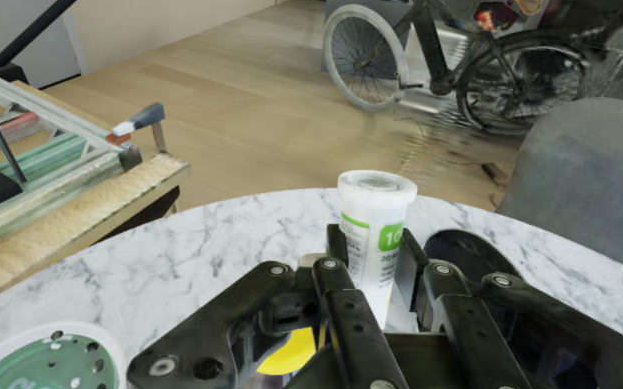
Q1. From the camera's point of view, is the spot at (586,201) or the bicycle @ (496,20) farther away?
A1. the bicycle @ (496,20)

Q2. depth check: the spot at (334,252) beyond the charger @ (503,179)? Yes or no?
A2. no

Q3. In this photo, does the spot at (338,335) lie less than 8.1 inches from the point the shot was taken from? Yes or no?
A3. yes

